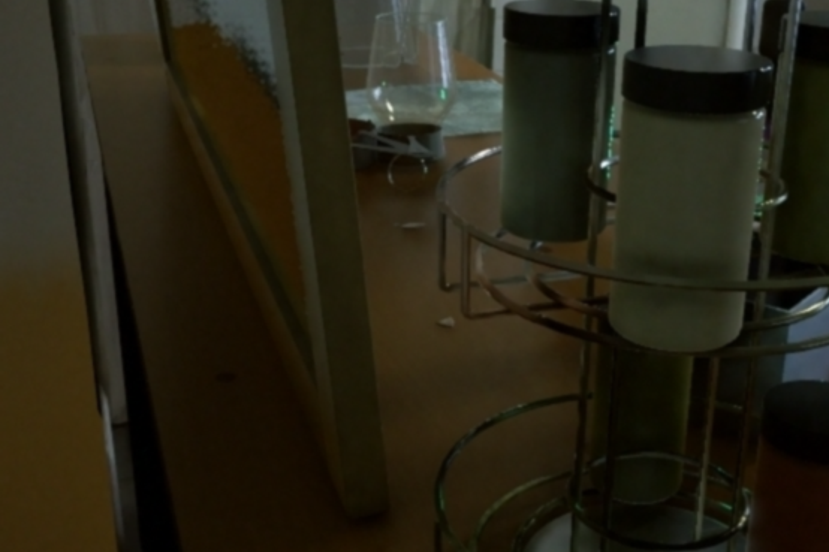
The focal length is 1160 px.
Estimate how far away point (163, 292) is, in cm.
76.1
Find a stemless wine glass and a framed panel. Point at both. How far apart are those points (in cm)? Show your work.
Stemless wine glass: at (413, 93), depth: about 109.7 cm
Framed panel: at (265, 69), depth: about 55.7 cm
Difference across the image: about 8.3 cm
Depth difference = 109.7 - 55.7 = 54.0 cm
Distance = sqrt(difference across the image^2 + depth difference^2) = sqrt(8.3^2 + 54.0^2) = 54.6 cm
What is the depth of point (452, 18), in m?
2.313
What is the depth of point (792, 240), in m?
0.432
